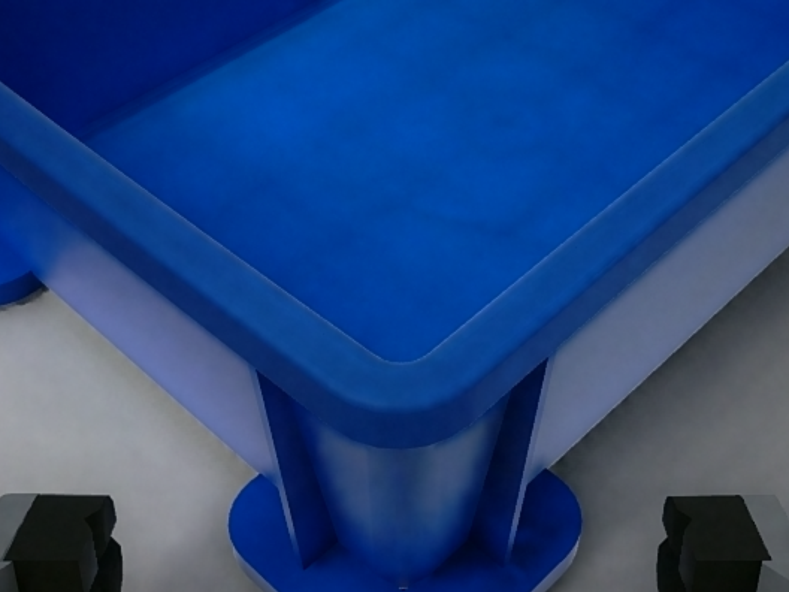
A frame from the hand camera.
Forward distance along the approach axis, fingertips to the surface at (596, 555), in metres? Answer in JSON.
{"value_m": 0.019}

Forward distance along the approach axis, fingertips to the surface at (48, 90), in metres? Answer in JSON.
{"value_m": 0.110}

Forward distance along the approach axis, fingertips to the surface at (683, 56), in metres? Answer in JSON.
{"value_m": 0.144}

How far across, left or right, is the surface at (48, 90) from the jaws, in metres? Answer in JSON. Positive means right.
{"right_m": -0.075}

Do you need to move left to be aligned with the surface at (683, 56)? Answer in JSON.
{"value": false}

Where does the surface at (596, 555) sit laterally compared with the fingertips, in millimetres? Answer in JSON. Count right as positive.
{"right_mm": 34}

